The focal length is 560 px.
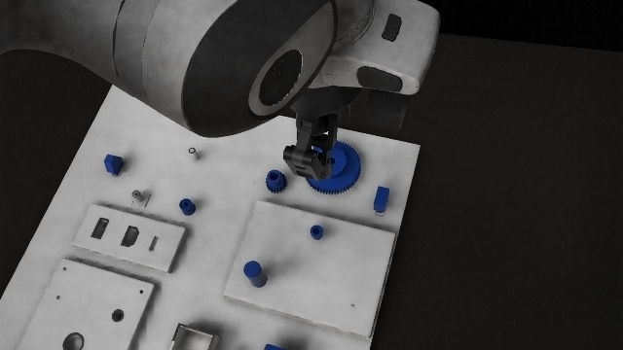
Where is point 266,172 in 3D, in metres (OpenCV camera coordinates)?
(-0.050, -0.003, 0.622)

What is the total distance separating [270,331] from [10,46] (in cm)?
35.4

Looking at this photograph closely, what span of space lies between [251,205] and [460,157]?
9.23 inches

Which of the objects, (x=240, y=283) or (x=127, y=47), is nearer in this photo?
(x=127, y=47)

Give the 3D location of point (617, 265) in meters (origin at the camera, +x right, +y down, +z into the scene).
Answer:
(0.299, 0.089, 0.548)

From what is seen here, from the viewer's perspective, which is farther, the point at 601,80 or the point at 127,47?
the point at 601,80

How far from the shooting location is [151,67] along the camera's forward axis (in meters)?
0.264

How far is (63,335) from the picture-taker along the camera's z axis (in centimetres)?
55.7

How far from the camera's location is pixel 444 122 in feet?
2.084

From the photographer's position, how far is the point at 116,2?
26.5 centimetres

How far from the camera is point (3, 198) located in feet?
2.128

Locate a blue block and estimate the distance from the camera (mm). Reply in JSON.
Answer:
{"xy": [111, 165], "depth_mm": 620}

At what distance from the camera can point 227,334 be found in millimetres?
550

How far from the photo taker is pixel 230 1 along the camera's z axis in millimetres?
253

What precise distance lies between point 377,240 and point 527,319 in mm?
160

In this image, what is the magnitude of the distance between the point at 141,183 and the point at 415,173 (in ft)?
1.001

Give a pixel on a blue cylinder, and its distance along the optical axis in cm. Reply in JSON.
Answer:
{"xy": [253, 272], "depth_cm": 52.3}

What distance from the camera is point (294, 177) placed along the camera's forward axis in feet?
2.021

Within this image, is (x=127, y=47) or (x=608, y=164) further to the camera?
(x=608, y=164)

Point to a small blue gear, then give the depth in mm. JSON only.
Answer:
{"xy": [274, 179], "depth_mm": 613}
